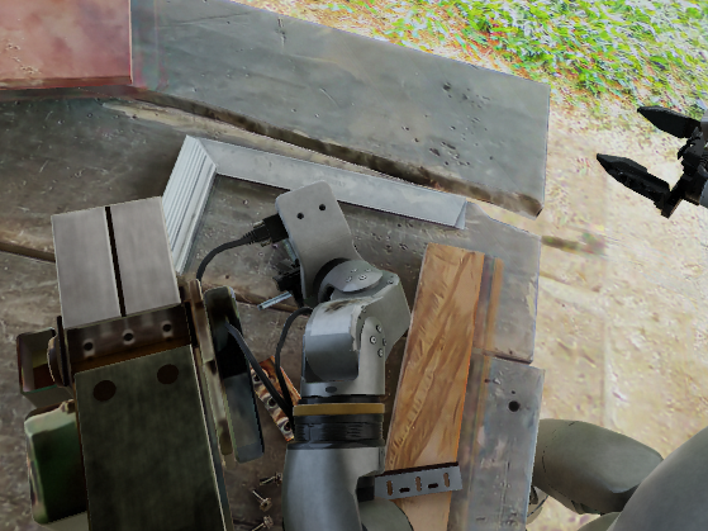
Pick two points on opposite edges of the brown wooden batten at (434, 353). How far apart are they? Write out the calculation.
Physical span ~ 21.6 cm
Edges: (419, 466), (449, 246)
Span in the image = sqrt((449 - 419)**2 + (466 - 246)**2) = 222 px
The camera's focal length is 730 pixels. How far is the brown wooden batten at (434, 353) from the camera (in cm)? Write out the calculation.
Depth = focal length * physical span / span in the image = 730 * 21.6 / 222 = 71.0 cm
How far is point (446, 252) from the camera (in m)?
0.75
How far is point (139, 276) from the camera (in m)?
0.53
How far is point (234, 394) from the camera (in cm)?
52.7
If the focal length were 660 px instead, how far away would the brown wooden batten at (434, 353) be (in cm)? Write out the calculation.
Depth = focal length * physical span / span in the image = 660 * 21.6 / 222 = 64.2 cm
